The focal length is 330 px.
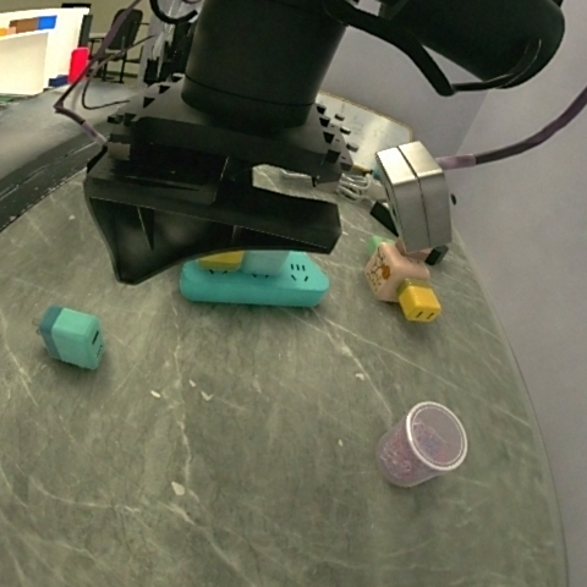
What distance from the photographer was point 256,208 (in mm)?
116

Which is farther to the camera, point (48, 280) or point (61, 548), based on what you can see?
point (48, 280)

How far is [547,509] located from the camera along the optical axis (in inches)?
8.95

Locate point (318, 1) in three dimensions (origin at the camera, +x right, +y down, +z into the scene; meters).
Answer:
(0.005, -0.094, 0.075)

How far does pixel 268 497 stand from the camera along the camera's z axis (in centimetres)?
19.9

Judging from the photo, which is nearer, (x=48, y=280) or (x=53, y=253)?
(x=48, y=280)

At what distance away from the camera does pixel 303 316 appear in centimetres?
34.1

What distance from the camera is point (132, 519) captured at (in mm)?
158

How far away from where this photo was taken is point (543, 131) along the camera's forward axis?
0.120 meters

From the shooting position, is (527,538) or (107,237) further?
(527,538)

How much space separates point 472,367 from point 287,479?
282 mm

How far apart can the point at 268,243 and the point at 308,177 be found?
18.52 inches

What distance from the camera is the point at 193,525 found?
170 millimetres

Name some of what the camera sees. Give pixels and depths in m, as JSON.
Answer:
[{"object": "round plastic container", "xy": [390, 444], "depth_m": 0.226}, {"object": "yellow plug", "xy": [421, 302], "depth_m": 0.344}, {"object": "pink cube socket", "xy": [377, 274], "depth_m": 0.396}, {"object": "teal triangular socket", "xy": [225, 284], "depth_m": 0.297}, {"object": "teal plug", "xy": [70, 338], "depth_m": 0.195}]

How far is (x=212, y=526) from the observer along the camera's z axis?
17.3 cm

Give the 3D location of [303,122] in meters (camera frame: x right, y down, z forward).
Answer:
(0.003, -0.071, 0.123)

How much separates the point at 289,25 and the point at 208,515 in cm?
25.9

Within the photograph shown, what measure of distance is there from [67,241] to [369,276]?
37.4cm
